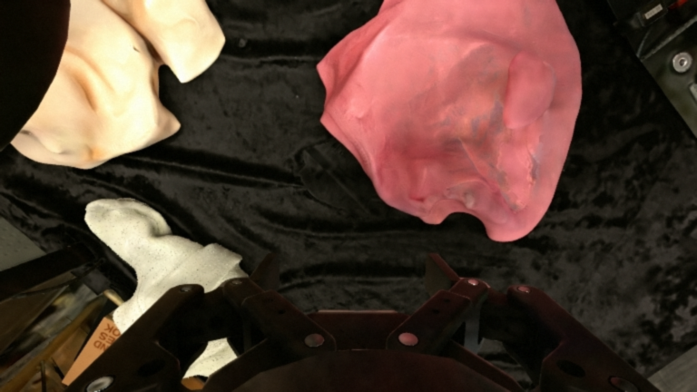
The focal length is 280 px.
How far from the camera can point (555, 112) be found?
9.18 inches

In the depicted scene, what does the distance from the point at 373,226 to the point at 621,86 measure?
0.942 feet

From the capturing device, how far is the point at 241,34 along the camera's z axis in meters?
0.28

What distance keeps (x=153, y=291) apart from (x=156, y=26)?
0.24m

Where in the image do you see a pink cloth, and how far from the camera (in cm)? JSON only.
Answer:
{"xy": [472, 132], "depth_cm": 26.9}

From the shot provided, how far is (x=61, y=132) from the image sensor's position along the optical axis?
23.6cm

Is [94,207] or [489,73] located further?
[94,207]

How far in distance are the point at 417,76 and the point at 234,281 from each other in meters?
0.23

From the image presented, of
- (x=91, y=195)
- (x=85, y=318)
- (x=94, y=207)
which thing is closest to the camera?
(x=94, y=207)

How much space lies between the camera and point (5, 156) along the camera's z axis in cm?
29.7

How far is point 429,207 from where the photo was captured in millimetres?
266

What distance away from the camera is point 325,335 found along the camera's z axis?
3.07 inches

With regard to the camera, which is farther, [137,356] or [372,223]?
[372,223]

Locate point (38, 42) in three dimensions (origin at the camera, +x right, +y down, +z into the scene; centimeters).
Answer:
(-1.5, -0.7, 1.3)

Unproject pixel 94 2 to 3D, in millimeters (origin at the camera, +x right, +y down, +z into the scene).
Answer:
(-201, -154, 220)

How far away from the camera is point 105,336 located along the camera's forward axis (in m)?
0.72

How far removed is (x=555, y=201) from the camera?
305mm

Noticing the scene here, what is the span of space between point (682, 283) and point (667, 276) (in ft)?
0.08
